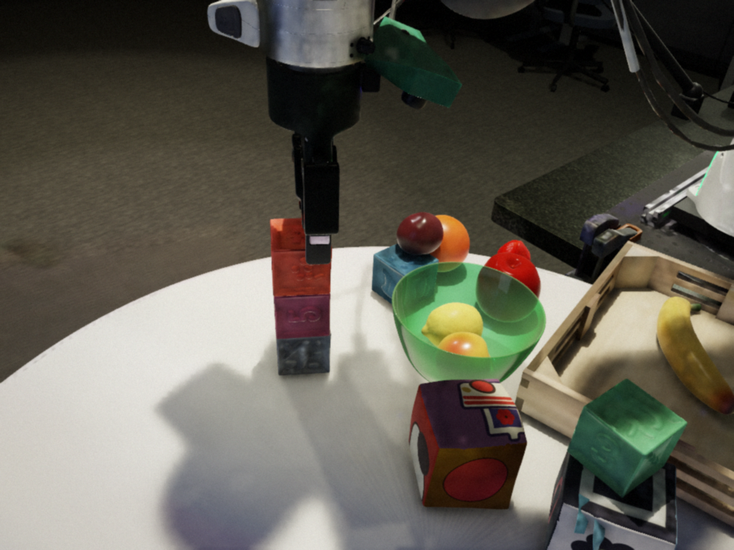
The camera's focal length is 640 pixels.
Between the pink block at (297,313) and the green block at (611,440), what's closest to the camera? the green block
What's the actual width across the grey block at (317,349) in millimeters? roughly 53 mm
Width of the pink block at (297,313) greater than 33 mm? yes
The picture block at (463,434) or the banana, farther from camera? the banana
